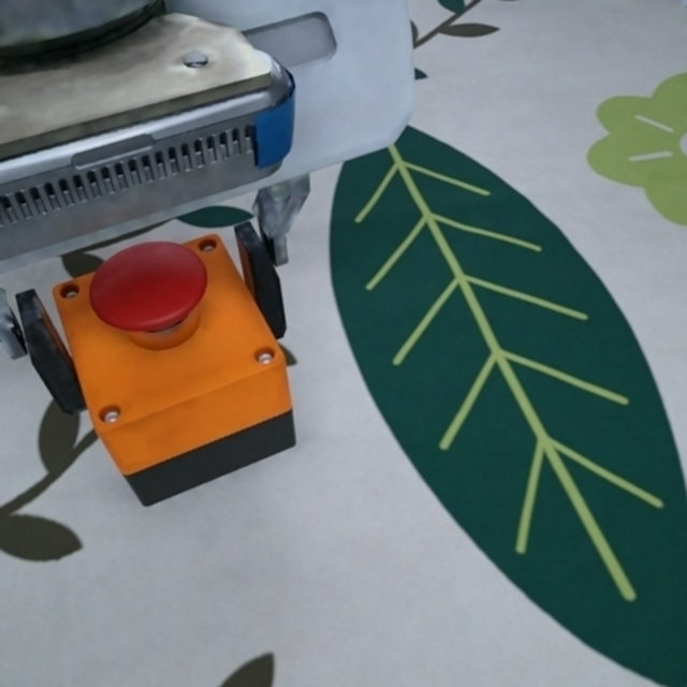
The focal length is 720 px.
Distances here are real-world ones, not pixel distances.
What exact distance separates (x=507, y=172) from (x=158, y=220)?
0.311m

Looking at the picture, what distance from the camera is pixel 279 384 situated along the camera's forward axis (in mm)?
275

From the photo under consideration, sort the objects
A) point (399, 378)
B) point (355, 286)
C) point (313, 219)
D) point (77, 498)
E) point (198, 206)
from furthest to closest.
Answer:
point (313, 219)
point (355, 286)
point (399, 378)
point (77, 498)
point (198, 206)

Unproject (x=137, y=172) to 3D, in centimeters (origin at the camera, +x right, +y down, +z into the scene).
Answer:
(-4.5, -3.7, 15.8)

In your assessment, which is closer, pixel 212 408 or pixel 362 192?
pixel 212 408

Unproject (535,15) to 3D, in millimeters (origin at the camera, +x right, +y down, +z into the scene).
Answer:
(159, -272, 599)

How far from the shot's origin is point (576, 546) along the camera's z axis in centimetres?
31.7

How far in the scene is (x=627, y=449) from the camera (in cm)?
34.5

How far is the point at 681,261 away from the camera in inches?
16.51

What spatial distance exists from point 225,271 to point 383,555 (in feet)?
0.463

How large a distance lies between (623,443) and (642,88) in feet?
1.012

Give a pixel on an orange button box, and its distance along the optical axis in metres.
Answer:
(127, 323), 0.250 metres

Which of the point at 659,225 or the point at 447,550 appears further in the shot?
the point at 659,225

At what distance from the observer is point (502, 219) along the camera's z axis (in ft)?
1.470

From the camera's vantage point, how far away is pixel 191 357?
268 mm

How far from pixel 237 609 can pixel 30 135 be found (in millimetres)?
224

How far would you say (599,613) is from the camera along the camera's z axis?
29.8 cm

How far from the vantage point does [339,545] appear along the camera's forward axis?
32.0cm
